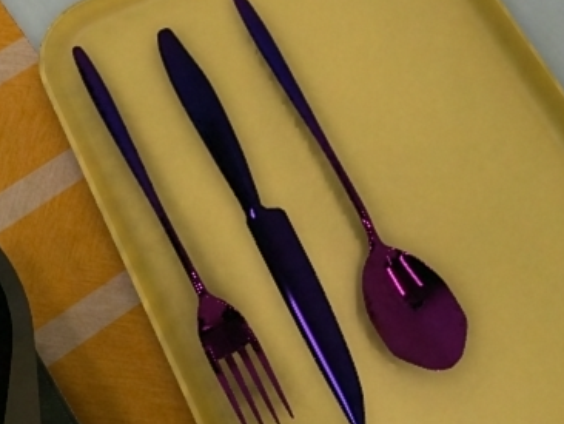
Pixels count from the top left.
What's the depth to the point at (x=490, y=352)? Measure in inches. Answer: 9.5
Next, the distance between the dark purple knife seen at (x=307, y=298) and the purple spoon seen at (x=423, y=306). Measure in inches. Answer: 2.0
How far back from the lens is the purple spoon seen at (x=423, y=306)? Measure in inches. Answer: 9.5
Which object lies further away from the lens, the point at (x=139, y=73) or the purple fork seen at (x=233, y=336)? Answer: point at (x=139, y=73)
